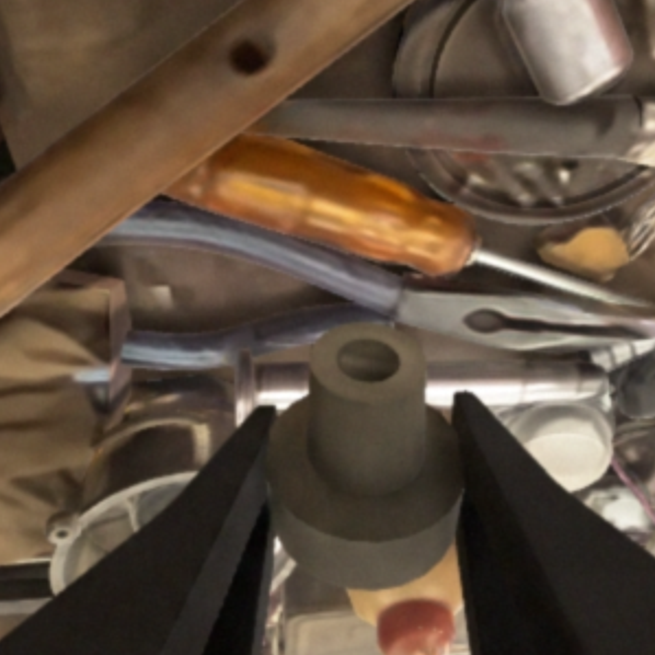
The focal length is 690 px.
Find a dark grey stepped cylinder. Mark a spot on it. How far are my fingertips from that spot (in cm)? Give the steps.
Where the fingertips would meet: at (364, 428), depth ~ 11.6 cm
Dark grey stepped cylinder: at (386, 456), depth ~ 9.1 cm
Forward = object depth - fingertip depth = 9.1 - 11.6 = -2.5 cm
Right of the fingertips ~ 0.4 cm
Down from the fingertips ~ -0.2 cm
Total distance = sqrt(forward**2 + right**2 + down**2) = sqrt((-2.5)**2 + 0.4**2 + (-0.2)**2) = 2.5 cm
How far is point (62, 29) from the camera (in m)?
0.165
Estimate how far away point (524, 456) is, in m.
0.086
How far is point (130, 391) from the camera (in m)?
0.239
